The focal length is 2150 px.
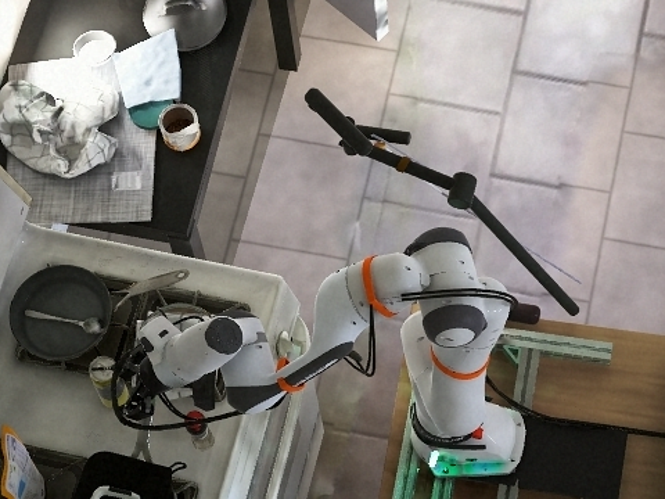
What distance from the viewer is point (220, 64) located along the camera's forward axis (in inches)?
188.66

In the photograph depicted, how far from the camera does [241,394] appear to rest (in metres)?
3.803

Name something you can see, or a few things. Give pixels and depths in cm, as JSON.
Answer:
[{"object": "dark grey pan", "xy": [50, 337], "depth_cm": 431.1}, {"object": "food pouch", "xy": [32, 487], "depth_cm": 411.8}, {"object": "cloth", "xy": [137, 72], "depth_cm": 476.9}, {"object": "crumpled checkered towel", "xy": [67, 135], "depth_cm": 467.7}]

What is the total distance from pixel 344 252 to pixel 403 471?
1161mm

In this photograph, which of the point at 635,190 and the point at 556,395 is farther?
the point at 635,190

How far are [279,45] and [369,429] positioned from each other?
1035mm

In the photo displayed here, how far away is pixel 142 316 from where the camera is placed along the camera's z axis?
4357 millimetres

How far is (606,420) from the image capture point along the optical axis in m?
4.377

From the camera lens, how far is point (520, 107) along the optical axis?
5532 mm

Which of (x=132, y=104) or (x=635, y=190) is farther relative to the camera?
(x=635, y=190)

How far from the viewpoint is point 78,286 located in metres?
4.351

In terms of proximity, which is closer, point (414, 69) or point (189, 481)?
point (189, 481)

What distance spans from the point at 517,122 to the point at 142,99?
118.2 cm

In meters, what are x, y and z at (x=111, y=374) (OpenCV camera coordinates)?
(-0.426, 0.242, 4.155)

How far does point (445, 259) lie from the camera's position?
3.732 meters

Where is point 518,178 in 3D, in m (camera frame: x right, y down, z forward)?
(0.472, -0.181, 5.447)

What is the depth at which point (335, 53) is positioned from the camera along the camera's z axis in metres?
5.639

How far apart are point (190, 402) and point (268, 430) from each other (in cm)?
19.5
